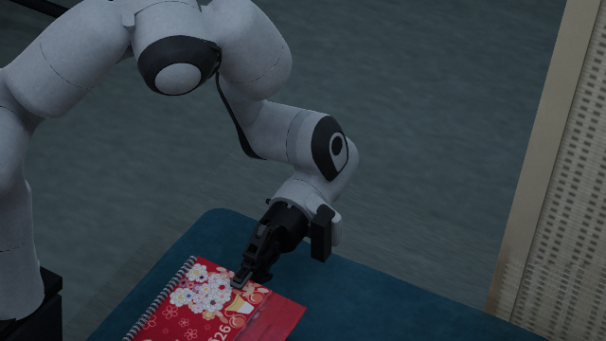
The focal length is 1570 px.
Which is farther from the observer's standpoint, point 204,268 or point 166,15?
point 204,268

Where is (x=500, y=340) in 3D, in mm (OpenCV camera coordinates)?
(332, 286, 2637)

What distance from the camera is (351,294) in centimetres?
269.7

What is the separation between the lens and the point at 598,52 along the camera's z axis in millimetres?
2372

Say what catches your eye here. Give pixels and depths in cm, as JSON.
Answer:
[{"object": "red spiral-bound calendar", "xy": [202, 306], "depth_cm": 245.8}]

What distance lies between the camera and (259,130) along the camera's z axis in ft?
8.468

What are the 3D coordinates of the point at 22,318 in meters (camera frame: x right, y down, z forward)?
(-0.460, 0.243, 2.569)

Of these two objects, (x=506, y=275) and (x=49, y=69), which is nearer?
(x=49, y=69)

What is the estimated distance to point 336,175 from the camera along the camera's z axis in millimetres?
2585

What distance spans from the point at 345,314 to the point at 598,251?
0.437 meters

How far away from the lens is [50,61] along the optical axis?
2.252 metres

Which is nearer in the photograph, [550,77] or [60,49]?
[60,49]

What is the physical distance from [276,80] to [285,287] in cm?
46.8

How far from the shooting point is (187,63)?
7.276ft

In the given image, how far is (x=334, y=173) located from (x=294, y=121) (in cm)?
10.9

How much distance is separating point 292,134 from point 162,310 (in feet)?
1.168

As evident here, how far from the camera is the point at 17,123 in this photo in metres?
2.360

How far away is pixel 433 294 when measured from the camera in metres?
2.714
